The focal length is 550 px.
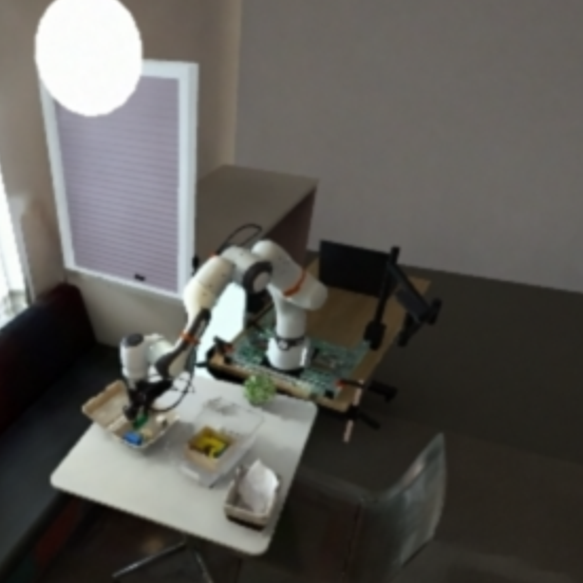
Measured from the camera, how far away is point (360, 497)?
214.3 centimetres

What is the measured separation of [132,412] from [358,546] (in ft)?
3.114

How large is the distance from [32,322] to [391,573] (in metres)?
1.811

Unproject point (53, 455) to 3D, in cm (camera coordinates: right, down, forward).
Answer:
(-98.1, 67.8, 207.8)

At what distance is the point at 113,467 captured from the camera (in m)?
1.735

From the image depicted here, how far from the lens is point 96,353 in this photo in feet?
9.015

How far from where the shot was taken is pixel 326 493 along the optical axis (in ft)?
7.082

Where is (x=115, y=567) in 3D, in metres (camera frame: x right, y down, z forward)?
(-0.750, 1.205, 2.136)

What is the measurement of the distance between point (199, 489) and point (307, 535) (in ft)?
1.649

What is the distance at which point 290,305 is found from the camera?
222.1cm

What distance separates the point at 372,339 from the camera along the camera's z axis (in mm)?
2543

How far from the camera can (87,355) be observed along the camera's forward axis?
8.935 ft

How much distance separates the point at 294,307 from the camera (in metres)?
2.228

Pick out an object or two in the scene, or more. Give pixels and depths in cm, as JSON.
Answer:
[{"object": "takeout food container", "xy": [100, 404], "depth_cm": 194.5}, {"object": "clear plastic bin", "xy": [229, 419], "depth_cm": 196.5}]
